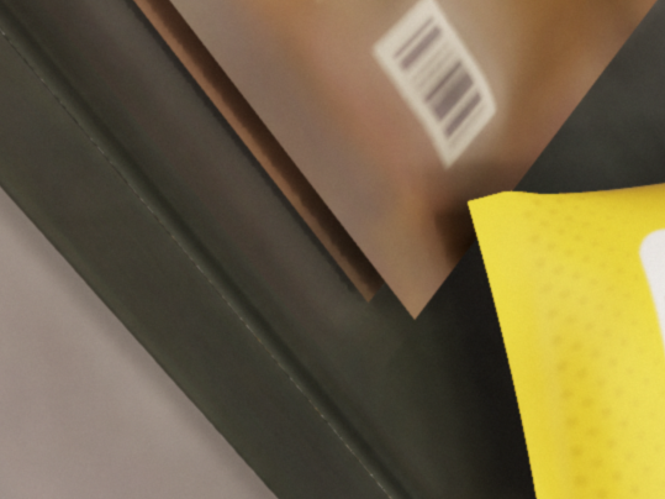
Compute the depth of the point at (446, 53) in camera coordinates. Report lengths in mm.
It's about 264 mm away.
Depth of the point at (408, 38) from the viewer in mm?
I'd estimate 257 mm.
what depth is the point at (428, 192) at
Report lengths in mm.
I'd say 261 mm.
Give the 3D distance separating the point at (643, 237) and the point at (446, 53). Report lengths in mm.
approx 72 mm
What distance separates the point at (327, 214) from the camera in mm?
About 262 mm from the camera.
